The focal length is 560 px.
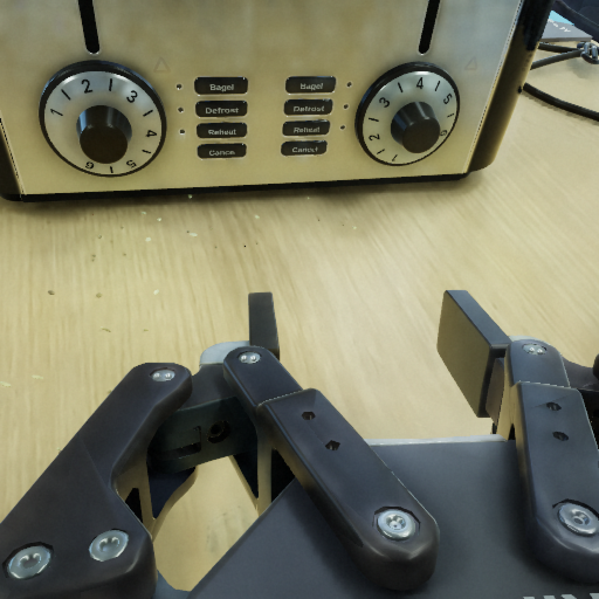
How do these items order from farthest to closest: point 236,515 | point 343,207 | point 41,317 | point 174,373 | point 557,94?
point 557,94, point 343,207, point 41,317, point 236,515, point 174,373

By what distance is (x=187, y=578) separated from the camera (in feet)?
0.519

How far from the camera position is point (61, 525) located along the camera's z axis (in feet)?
0.261

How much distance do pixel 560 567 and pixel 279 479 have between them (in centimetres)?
4.9

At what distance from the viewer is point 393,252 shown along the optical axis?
27.3 cm

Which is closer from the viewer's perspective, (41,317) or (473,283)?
(41,317)

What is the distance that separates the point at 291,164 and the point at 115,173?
8.4 centimetres

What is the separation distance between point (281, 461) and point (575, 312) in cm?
19.8

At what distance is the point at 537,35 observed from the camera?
267 mm

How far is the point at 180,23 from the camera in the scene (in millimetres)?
222

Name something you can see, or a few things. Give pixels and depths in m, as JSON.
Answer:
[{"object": "power cord", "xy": [587, 53], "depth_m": 0.462}]

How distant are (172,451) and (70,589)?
0.167 ft

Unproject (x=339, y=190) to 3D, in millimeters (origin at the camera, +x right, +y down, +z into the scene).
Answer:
(22, -60, 309)

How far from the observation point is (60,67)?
224 mm

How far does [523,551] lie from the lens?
7.9cm

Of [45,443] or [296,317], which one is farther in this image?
[296,317]

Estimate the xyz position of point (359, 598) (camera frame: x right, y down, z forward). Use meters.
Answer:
(0.008, 0.039, 0.073)

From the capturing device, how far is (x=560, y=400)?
0.338ft
